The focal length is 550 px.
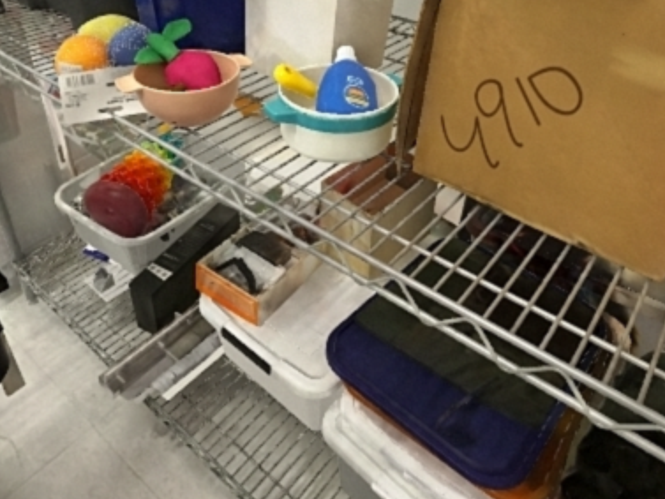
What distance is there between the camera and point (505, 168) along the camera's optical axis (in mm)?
467

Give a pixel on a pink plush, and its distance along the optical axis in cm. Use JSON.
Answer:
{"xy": [189, 66], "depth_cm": 59.1}

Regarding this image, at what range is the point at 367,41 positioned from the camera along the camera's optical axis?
2.193 ft

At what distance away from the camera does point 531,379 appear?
399 mm

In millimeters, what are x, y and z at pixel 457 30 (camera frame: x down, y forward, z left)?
(-180, 424, -100)

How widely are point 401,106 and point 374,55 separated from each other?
0.844 ft

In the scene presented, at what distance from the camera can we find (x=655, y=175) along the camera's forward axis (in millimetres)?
399

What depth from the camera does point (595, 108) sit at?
39.7cm

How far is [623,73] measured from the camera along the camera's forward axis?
0.373 m

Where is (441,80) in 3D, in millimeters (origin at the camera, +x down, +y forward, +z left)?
(-150, 459, -93)

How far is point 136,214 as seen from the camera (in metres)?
1.095

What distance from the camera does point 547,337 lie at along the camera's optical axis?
39.9 cm
